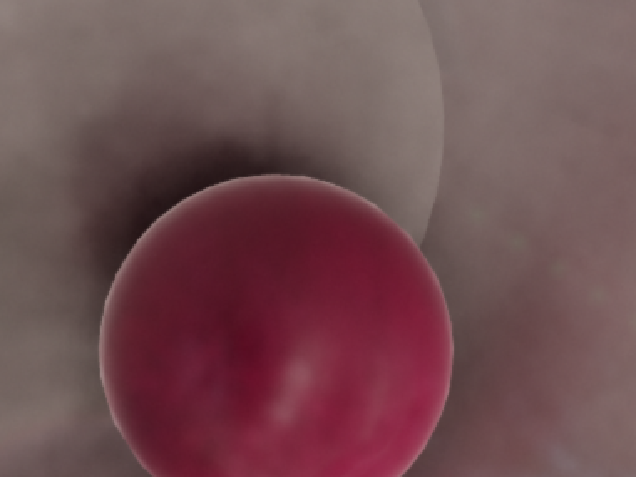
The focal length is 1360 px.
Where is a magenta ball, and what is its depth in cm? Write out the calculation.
Pixel: (241, 287)
Edges: (151, 226), (401, 476)
Size in the image = sqrt((401 - 151)^2 + (476 - 226)^2) = 354 px
True size: about 4.7 cm
Distance = focal length * true size / size in the image = 1360 * 4.7 / 354 = 18.1 cm
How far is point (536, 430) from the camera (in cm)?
21.3
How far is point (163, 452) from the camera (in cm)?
17.8
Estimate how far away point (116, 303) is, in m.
0.181
